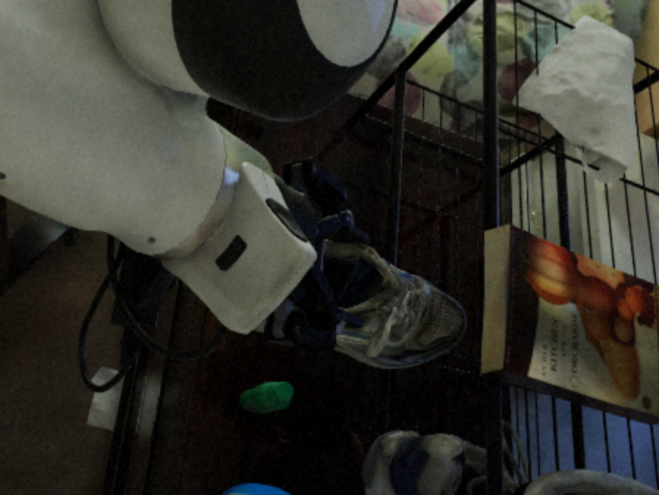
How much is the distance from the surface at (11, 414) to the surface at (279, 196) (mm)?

1218

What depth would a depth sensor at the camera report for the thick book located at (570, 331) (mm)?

525

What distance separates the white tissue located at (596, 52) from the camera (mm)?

713

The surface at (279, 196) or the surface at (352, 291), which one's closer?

surface at (279, 196)

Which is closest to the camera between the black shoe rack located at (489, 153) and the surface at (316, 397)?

black shoe rack located at (489, 153)

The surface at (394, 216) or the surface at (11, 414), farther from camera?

surface at (11, 414)

